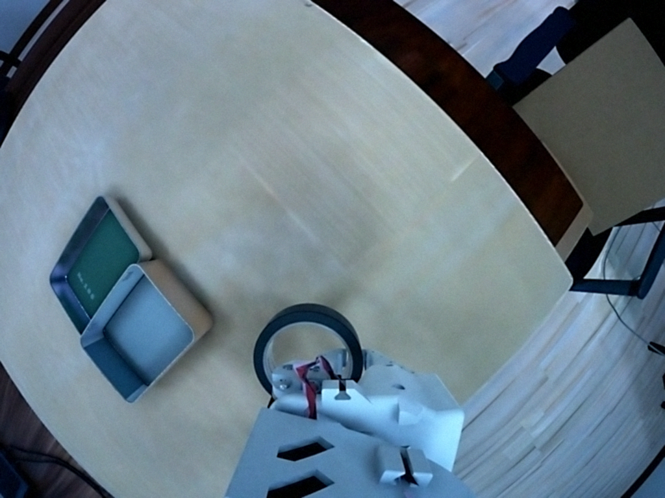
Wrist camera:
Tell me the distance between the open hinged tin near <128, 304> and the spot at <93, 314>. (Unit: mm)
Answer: 50 millimetres
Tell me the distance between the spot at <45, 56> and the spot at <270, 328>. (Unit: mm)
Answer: 488 millimetres
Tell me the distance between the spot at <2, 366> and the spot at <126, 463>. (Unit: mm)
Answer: 289 millimetres
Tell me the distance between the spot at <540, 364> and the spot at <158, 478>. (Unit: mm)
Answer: 1357 millimetres
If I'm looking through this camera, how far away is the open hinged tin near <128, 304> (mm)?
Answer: 236 millimetres
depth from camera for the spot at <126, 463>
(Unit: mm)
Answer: 250 millimetres
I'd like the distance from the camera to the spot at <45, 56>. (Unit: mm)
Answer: 237 millimetres
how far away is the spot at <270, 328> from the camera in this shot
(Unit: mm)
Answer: 163 millimetres
